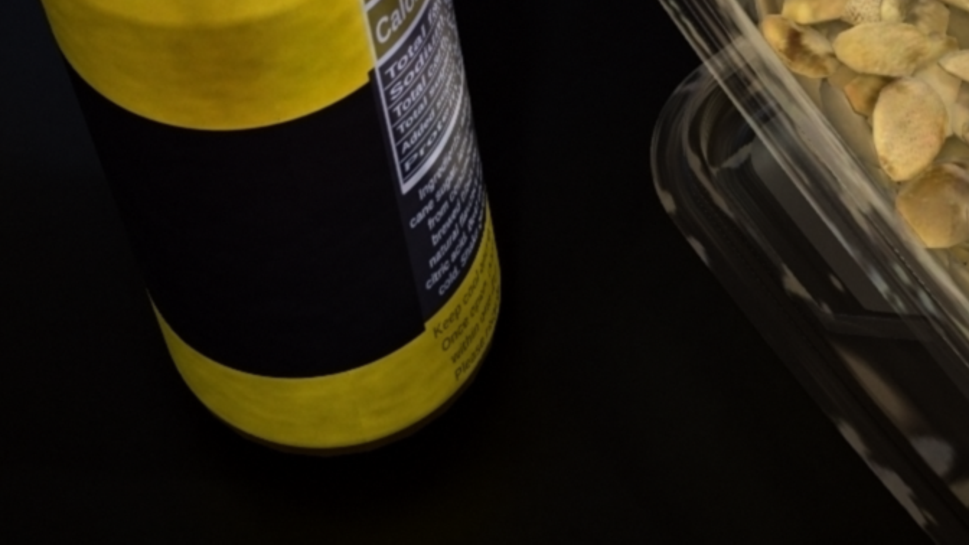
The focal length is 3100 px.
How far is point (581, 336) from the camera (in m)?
0.525
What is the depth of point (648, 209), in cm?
53.7
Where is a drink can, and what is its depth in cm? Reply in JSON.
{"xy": [338, 267], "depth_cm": 45.7}
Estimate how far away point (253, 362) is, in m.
0.480
